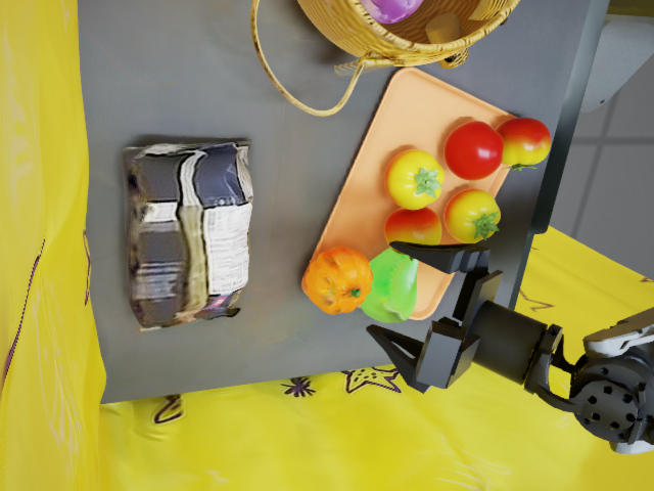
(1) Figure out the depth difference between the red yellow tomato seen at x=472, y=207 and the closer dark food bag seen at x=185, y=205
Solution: The red yellow tomato seen at x=472, y=207 is 13.2 cm farther back.
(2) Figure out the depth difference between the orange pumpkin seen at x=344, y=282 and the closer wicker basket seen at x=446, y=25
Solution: The orange pumpkin seen at x=344, y=282 is 9.2 cm farther back.
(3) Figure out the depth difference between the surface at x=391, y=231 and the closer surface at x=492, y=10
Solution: The surface at x=391, y=231 is 11.4 cm farther back.
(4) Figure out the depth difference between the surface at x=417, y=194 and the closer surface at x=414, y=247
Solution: The surface at x=417, y=194 is 13.1 cm farther back.
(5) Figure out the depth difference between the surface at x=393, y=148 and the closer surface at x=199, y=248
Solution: The surface at x=393, y=148 is 9.9 cm farther back.
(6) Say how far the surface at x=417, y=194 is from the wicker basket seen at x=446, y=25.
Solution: ~18.6 cm
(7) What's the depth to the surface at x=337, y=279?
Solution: Around 63.7 cm.
